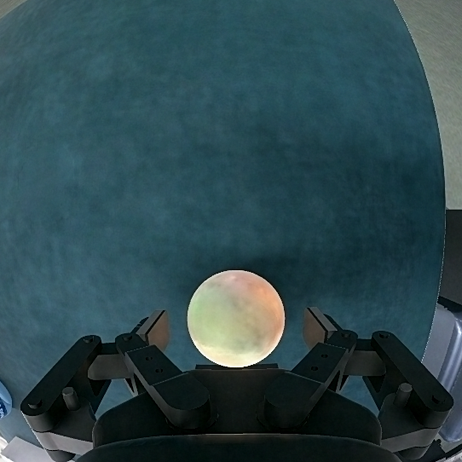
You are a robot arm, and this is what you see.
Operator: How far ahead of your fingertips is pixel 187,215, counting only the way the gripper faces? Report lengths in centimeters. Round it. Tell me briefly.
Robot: About 4 cm.
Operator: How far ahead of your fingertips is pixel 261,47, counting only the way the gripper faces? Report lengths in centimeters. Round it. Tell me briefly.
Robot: About 4 cm.
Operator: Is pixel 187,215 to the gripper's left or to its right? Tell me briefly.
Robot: Left, that's it.
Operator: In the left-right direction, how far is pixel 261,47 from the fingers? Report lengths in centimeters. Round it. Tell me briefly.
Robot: From here, 2 cm right.
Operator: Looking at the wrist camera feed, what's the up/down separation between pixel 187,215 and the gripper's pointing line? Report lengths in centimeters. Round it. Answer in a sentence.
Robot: Nudge it 7 cm up.
